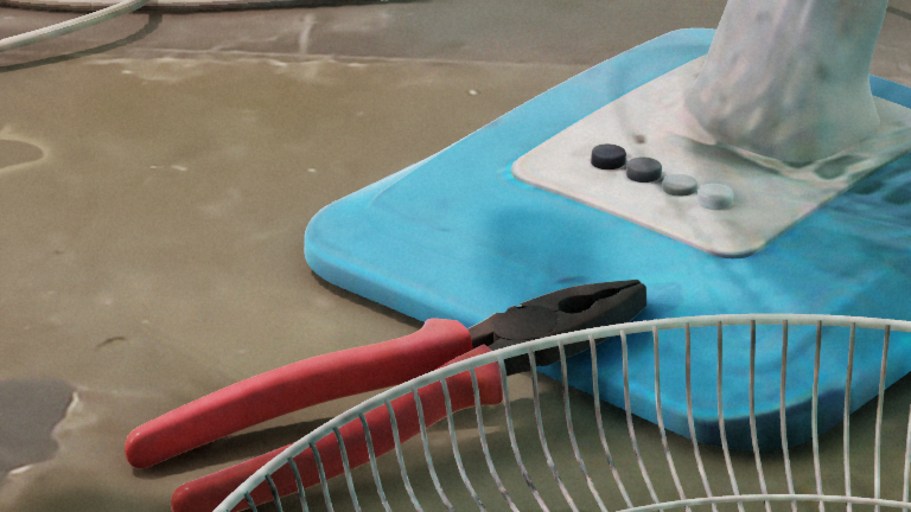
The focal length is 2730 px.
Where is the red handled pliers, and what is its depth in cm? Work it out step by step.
Position in the image: (492, 334)
Edges: (125, 442), (645, 285)
Size in the image = sqrt((645 - 125)^2 + (442 - 285)^2) = 543 px
Real size: about 19.1 cm
Depth = focal length * real size / size in the image = 2730 * 19.1 / 543 = 96.0 cm
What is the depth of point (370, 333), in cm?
99.4
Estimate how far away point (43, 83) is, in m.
1.180
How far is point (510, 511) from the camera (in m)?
0.892
